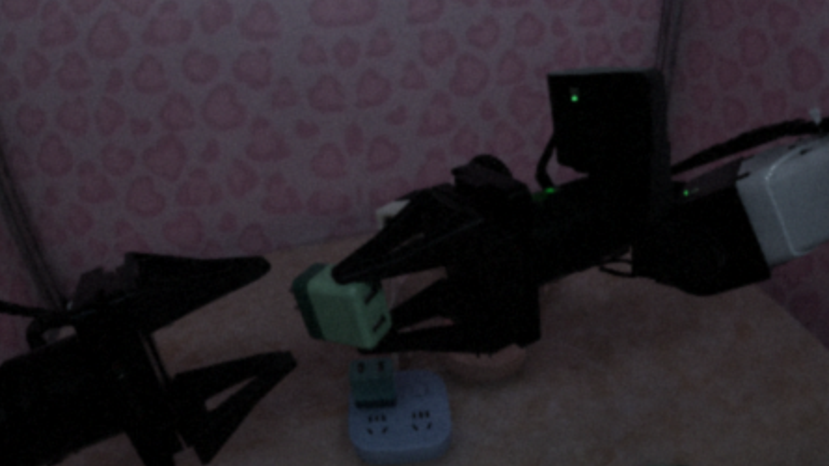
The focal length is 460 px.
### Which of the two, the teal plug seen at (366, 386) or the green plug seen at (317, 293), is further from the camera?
the teal plug

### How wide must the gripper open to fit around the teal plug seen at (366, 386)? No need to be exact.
4 cm

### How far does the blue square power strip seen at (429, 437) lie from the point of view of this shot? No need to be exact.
40 cm

